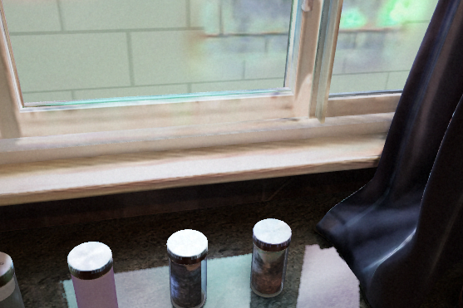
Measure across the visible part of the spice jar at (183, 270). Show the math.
Actual size ≈ 4.2 cm
Endpoints: (168, 270), (206, 270)
Size in pixels = 206 − 168 = 38 px
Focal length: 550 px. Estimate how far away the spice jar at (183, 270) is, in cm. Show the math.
Distance = focal length × actual size / size in pixels = 550 × 4.2 / 38 = 60.8 cm
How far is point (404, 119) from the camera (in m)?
0.770
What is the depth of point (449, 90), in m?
0.741
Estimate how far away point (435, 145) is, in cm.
77.8
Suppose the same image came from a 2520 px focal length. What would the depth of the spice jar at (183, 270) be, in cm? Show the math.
Distance = focal length × actual size / size in pixels = 2520 × 4.2 / 38 = 278.5 cm
